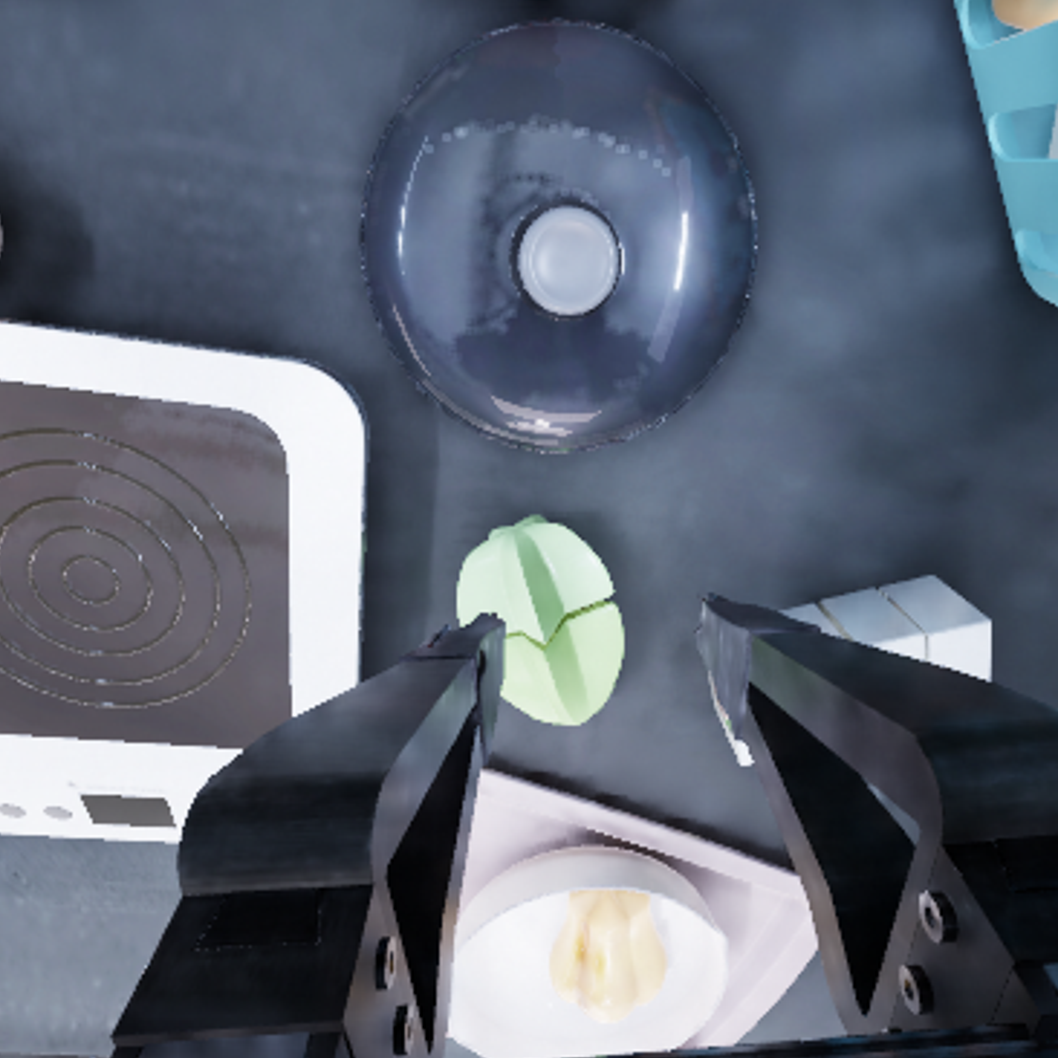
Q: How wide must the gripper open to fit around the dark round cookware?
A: 11.1 cm
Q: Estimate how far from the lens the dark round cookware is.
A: 19.1 cm
